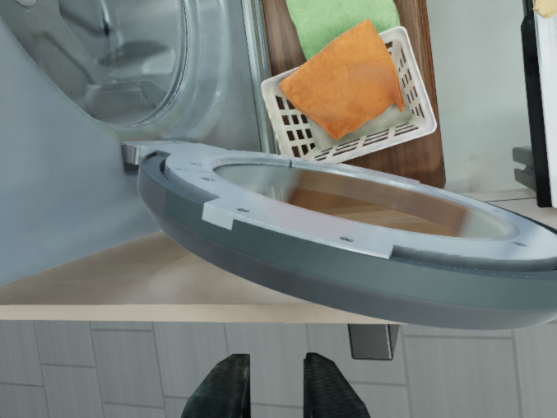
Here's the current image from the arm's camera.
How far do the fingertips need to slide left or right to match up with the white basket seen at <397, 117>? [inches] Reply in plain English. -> In the left-right direction, the white basket seen at <397, 117> is displaced from the claw by 4.9 in right.
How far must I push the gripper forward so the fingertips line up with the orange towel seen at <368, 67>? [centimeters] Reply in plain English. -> Moving straight along its axis, the tool tip reaches the level of the orange towel seen at <368, 67> after 25.7 cm.
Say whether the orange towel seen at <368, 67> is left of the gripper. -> No
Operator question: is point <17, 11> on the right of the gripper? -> No
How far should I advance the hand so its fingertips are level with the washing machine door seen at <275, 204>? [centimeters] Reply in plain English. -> In the gripper's forward direction, the gap from the tips to the washing machine door seen at <275, 204> measures 2.4 cm.
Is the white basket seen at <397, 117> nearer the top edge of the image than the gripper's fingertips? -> Yes.
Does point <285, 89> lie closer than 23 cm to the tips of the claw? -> No
